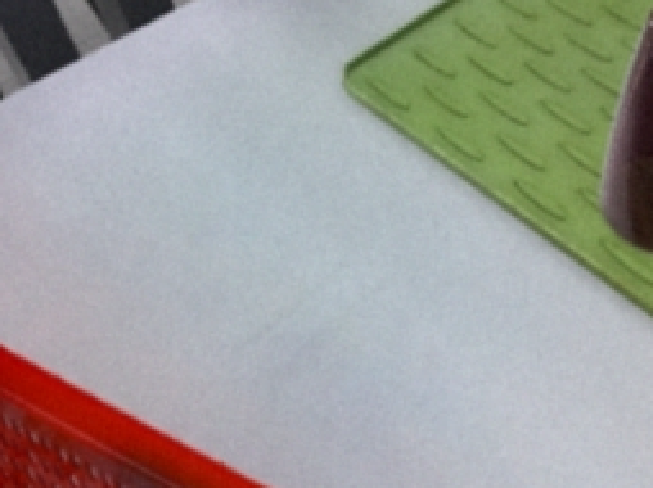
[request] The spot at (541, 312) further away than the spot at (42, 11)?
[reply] No
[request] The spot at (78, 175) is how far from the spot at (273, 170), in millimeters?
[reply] Best guess: 121 mm.
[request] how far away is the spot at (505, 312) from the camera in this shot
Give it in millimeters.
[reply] It's roughly 443 mm from the lens.
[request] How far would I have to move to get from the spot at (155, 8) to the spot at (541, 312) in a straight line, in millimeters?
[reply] Straight line: 501 mm.
